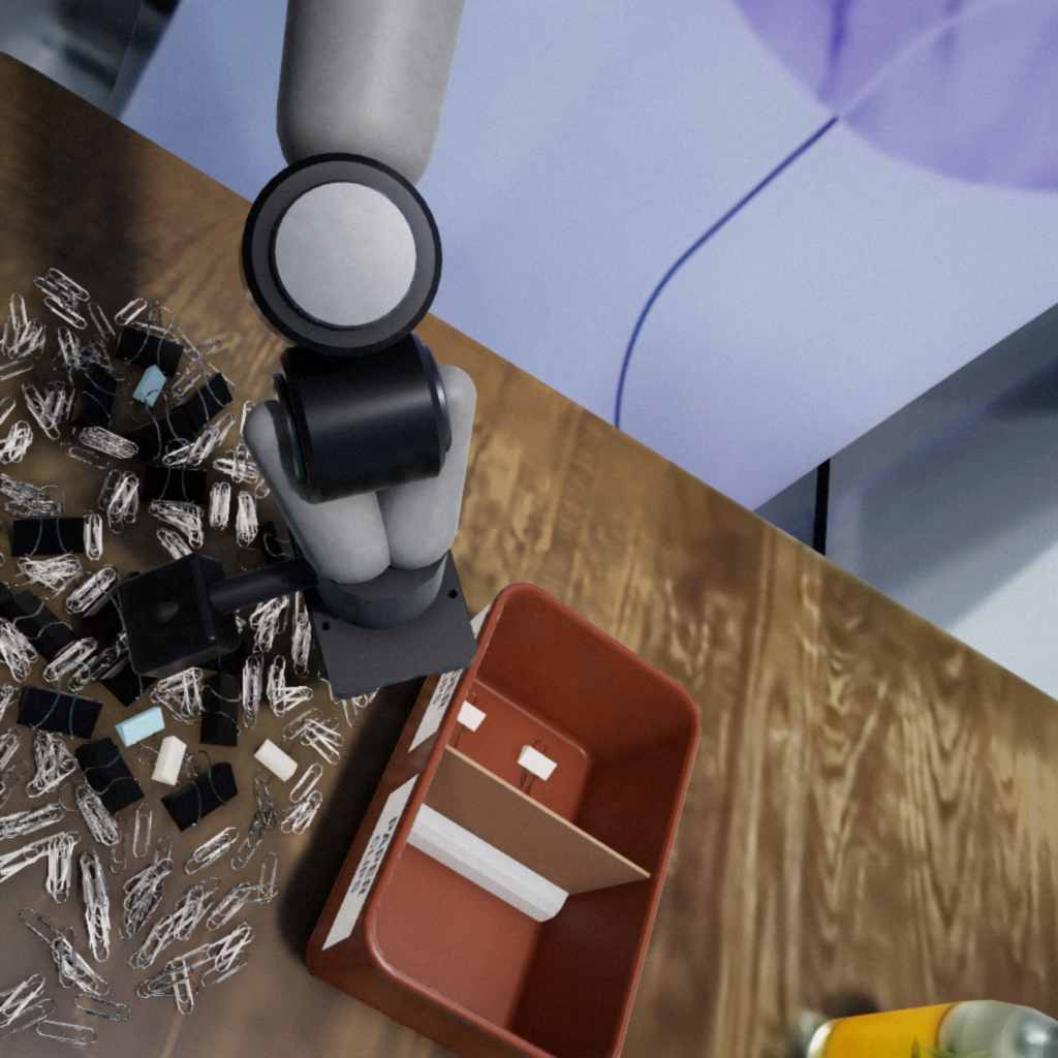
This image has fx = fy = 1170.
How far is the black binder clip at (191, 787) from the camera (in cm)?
51.7
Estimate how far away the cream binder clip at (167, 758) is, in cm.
53.6
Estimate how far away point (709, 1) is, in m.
0.98
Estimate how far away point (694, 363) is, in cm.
115.4
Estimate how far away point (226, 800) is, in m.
0.55
